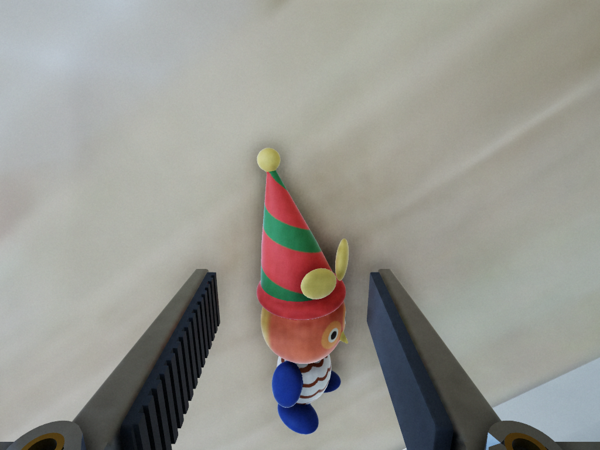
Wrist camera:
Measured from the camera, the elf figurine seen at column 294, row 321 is 11.3 cm away.
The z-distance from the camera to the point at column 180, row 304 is 9.9 cm.
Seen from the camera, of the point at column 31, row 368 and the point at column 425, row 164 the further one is the point at column 31, row 368.
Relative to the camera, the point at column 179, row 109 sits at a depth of 12.0 cm.
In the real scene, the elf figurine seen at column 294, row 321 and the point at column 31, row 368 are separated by 13.2 cm, point to point.
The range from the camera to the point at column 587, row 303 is 14.6 cm.
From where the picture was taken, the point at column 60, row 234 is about 13.6 cm away.
